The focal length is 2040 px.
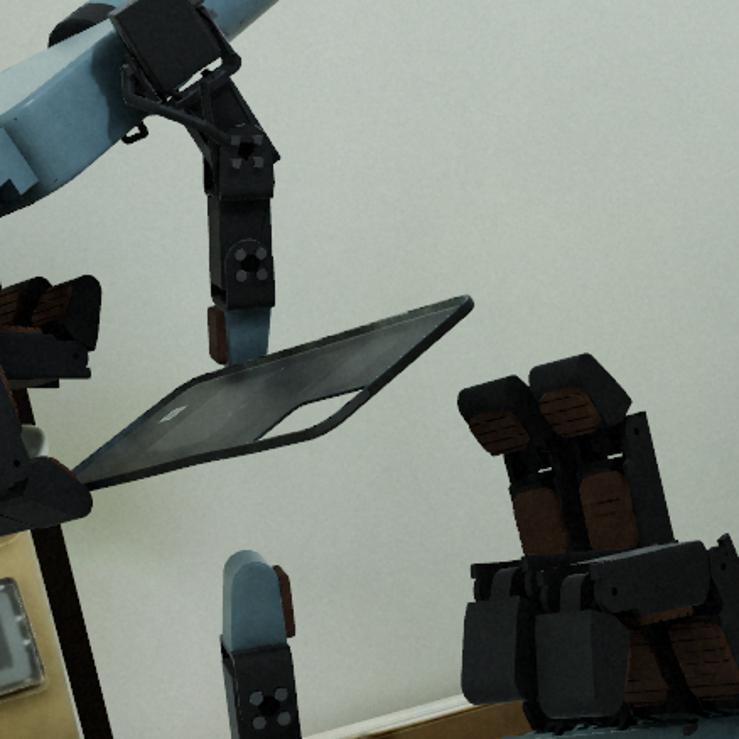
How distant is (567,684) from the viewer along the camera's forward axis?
0.520 meters

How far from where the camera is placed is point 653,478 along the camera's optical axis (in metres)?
0.626

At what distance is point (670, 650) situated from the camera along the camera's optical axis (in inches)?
22.56

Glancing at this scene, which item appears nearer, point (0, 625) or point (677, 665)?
point (677, 665)

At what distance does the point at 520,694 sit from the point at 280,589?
0.267 feet

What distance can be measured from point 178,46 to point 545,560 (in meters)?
0.229

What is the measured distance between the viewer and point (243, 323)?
0.687m

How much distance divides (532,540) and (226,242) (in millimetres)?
143

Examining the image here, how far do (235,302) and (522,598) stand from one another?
0.187 m

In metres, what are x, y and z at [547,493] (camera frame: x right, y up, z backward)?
(0.056, -0.039, -0.636)

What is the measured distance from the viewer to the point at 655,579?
0.535 m

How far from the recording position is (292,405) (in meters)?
0.596

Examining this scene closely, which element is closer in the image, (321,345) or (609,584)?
(609,584)

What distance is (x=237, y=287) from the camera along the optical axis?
0.679m

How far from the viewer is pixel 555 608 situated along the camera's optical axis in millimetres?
535

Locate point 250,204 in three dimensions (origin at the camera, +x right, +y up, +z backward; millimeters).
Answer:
(-40, 55, -680)

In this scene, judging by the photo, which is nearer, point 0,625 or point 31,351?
point 31,351
